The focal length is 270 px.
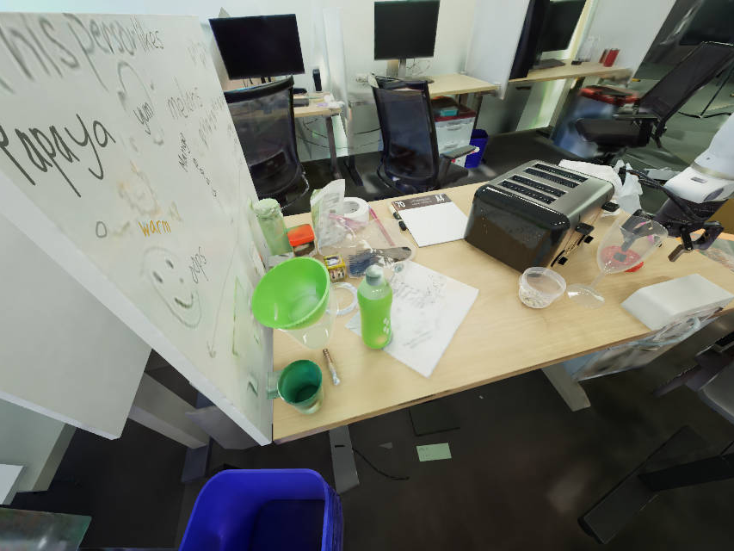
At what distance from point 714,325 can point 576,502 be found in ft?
4.276

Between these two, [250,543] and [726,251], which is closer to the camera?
[250,543]

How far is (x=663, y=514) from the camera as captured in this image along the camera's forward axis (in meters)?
0.929

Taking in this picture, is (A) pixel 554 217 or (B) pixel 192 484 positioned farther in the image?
(B) pixel 192 484

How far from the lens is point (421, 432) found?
3.611ft

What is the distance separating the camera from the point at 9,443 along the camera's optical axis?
1.564ft

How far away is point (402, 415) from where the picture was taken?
117.8 centimetres

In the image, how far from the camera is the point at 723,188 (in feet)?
1.607

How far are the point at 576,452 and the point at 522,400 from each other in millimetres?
233

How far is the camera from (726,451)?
704mm

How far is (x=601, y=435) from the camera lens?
1.100m

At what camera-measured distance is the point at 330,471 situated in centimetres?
104.5

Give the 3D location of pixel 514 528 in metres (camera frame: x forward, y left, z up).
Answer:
(0.917, -0.499, -0.857)

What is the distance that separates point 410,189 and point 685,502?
1.894 m

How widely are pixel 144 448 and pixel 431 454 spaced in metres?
1.204

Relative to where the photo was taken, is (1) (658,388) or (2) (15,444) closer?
(2) (15,444)

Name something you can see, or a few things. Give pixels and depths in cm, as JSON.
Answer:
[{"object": "green cup", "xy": [307, 386], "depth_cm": 52.8}, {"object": "white paper sheet", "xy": [413, 323], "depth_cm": 62.7}, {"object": "clear wine glass", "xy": [624, 237], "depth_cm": 51.6}, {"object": "green bowl", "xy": [284, 281], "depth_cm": 53.8}]

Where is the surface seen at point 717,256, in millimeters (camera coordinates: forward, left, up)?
(938, -1210, 66)
